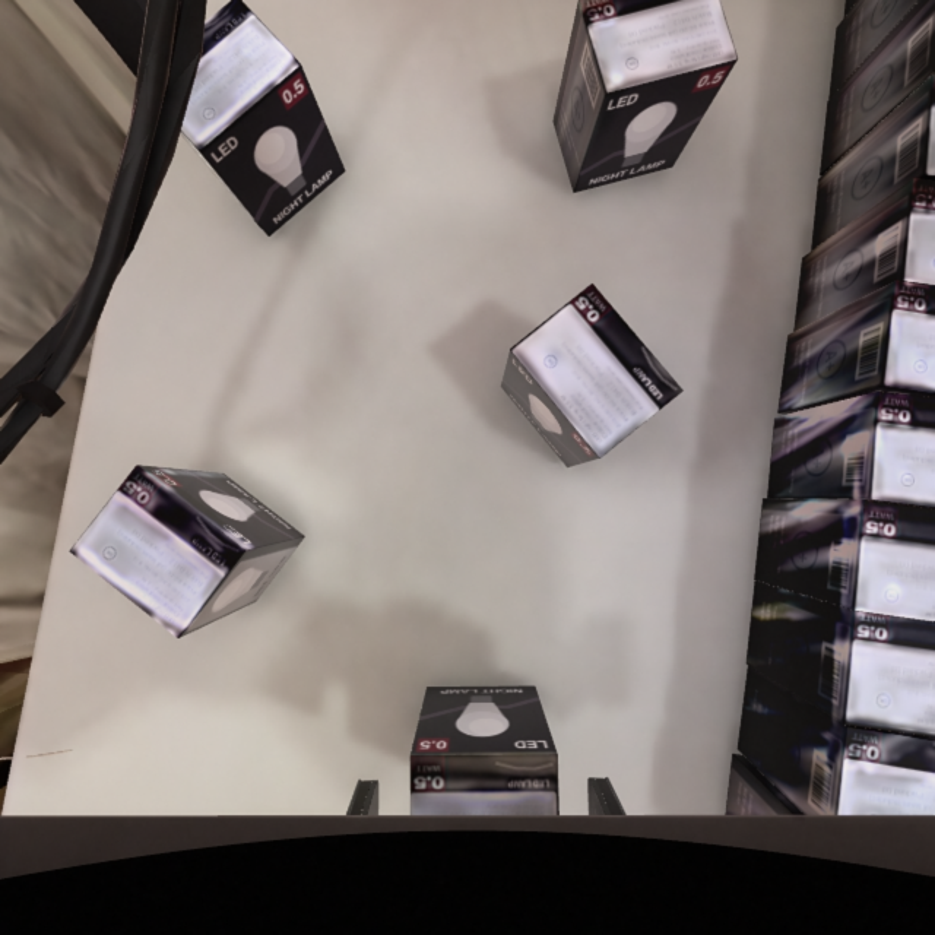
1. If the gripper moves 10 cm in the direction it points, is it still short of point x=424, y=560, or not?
no
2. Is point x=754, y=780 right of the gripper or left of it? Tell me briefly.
Point x=754, y=780? right.
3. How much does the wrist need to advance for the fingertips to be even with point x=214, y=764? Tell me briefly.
Close to 5.3 cm.
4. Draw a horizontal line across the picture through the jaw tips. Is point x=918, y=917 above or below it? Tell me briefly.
In the picture, point x=918, y=917 is below the jaw tips.
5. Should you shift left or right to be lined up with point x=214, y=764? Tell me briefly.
Left, no doubt.
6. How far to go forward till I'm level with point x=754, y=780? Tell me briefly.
3.1 cm ahead.
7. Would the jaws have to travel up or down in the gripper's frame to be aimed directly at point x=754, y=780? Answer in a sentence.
Move the gripper down.
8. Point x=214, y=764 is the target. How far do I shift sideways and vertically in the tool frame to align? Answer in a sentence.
You'd move 12.1 cm left and 1.9 cm down.
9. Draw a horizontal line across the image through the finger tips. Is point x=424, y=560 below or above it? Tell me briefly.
In the image, point x=424, y=560 is above the finger tips.
